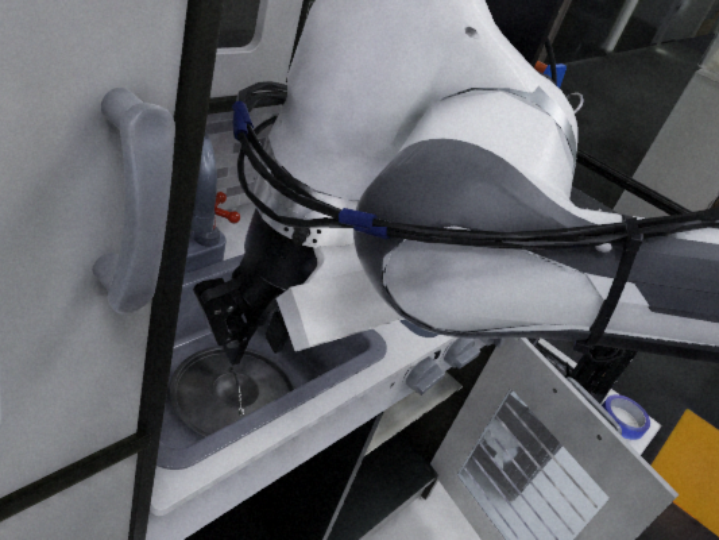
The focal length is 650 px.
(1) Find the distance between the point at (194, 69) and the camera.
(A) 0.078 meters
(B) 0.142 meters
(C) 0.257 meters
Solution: (C) 0.257 meters
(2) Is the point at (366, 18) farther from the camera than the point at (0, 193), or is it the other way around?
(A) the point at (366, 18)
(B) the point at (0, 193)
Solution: (A) the point at (366, 18)
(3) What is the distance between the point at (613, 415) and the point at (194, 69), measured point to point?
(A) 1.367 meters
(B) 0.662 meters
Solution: (A) 1.367 meters
